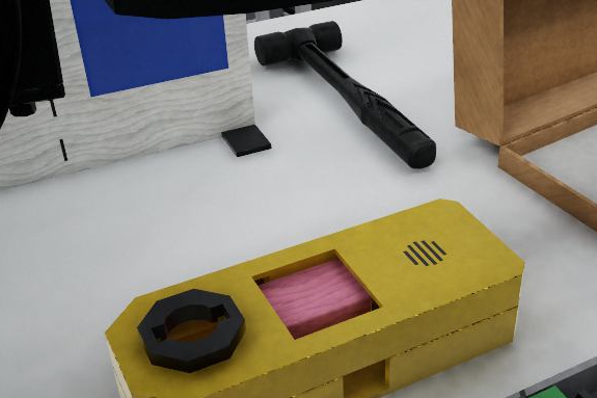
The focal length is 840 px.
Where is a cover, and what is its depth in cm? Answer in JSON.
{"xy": [239, 372], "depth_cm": 34.5}
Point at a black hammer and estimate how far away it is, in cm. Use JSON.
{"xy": [401, 139], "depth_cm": 54.6}
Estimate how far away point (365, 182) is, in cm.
53.9
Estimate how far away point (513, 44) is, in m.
0.577
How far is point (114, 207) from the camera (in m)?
0.514
